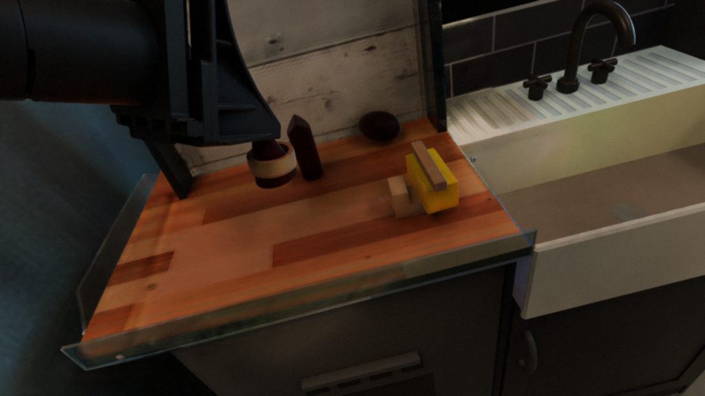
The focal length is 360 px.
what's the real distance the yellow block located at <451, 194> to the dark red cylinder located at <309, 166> 17.1 cm
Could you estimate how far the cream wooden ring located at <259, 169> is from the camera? 29.9 cm
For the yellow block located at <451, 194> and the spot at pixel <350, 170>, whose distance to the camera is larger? the spot at pixel <350, 170>
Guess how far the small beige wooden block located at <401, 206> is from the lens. 34.3 cm
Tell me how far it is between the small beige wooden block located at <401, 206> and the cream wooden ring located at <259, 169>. 13.4 cm
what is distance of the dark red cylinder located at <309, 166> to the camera 41.6 cm
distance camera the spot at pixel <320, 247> 34.4 cm
